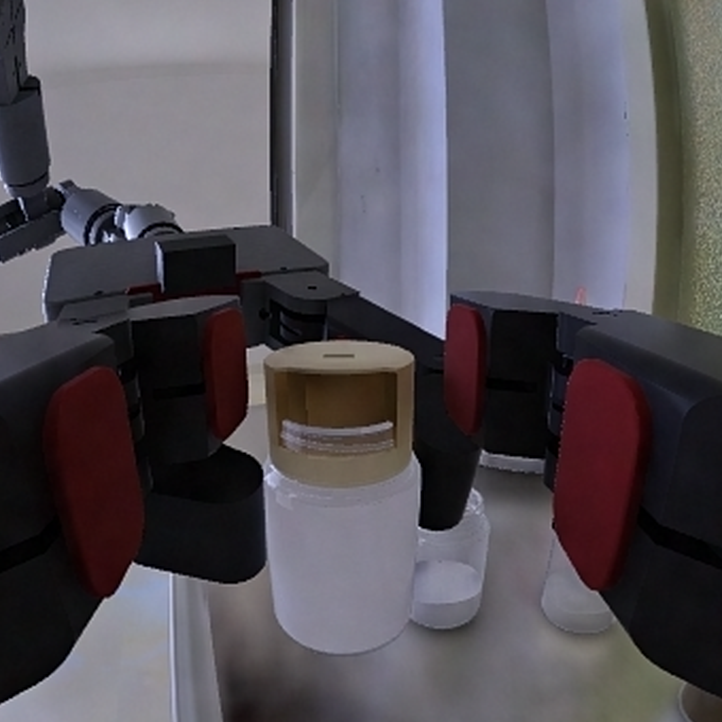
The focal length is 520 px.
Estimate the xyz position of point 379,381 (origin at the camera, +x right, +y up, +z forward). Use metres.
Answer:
(0.005, -0.006, 0.147)

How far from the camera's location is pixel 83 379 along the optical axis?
68mm

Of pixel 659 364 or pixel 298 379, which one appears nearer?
pixel 659 364

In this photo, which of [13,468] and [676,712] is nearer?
[13,468]

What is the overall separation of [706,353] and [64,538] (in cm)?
9.8

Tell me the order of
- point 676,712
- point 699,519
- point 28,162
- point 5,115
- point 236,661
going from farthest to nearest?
point 28,162
point 5,115
point 236,661
point 676,712
point 699,519

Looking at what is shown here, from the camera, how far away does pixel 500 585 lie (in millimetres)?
325

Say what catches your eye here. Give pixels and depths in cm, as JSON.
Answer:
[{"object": "beige cap", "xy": [372, 393], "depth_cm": 14.7}, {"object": "white salt jar", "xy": [357, 548], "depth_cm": 14.8}]

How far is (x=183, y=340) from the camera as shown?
0.397ft

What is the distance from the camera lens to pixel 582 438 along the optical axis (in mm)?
77

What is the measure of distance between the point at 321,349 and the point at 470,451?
6.0cm

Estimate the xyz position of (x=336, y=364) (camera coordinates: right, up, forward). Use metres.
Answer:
(-0.007, -0.001, 0.150)

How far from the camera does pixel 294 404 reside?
149 millimetres

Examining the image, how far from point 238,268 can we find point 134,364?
0.19 metres

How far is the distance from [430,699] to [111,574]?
0.740ft

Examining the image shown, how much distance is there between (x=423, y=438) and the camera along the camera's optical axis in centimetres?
17.5

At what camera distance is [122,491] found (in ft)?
0.26

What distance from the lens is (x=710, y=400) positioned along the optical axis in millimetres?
50
